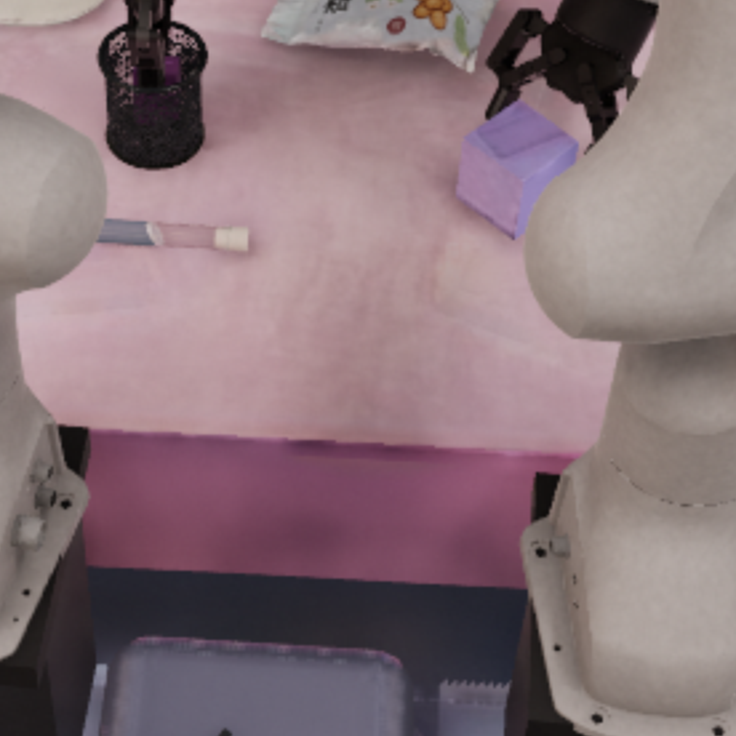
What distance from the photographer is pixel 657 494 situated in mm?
1253

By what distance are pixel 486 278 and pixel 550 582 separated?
1.016ft

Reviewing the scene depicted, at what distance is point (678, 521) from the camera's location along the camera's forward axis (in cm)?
126.4

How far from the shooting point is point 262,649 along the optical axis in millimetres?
1324

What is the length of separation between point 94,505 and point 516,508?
33.2 centimetres

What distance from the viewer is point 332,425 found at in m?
1.479

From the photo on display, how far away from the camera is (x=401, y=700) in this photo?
131.1 cm

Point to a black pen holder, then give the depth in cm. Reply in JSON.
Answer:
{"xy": [142, 137], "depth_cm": 161.1}

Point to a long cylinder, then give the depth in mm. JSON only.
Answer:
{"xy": [190, 236], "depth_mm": 1569}

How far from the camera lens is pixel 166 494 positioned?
1.529 metres

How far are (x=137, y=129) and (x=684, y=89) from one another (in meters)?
0.668

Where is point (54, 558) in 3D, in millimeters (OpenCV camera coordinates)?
(-218, 133, 1357)

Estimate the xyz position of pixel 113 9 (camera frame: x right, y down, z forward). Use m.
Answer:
(-0.234, -0.329, 1.765)

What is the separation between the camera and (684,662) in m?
1.272

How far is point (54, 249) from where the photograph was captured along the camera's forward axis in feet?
3.596

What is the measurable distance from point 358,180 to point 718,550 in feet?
1.700
